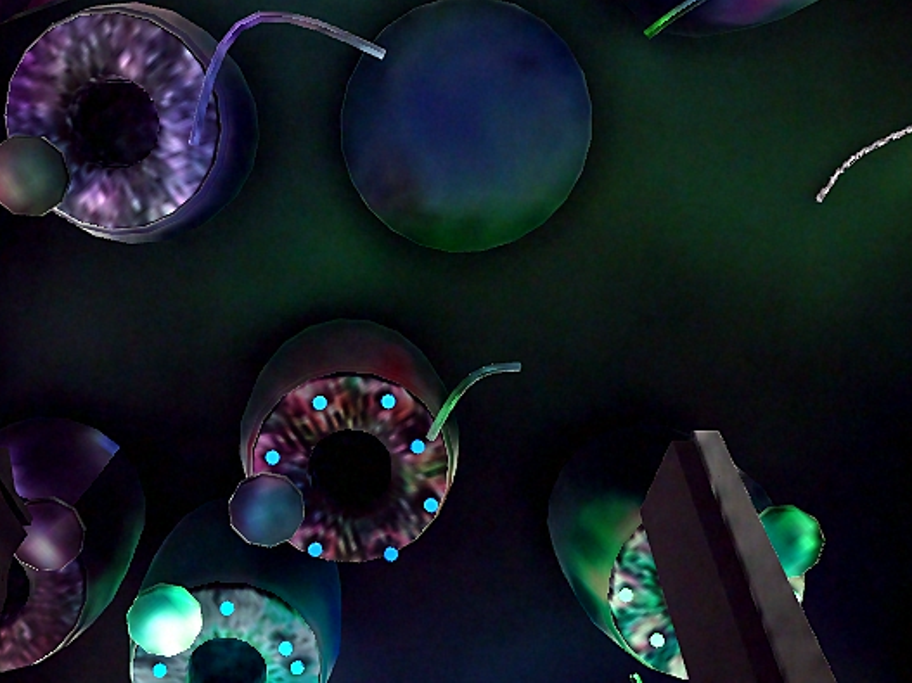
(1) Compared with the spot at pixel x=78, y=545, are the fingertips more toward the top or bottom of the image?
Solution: top
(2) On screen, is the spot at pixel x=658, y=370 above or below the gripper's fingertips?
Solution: above
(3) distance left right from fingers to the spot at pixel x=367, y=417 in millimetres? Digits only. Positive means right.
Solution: +7
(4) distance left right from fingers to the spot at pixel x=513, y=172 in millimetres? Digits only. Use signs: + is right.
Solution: +41
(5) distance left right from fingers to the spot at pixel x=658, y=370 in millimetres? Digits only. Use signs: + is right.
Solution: +86
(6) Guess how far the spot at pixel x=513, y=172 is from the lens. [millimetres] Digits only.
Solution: 194
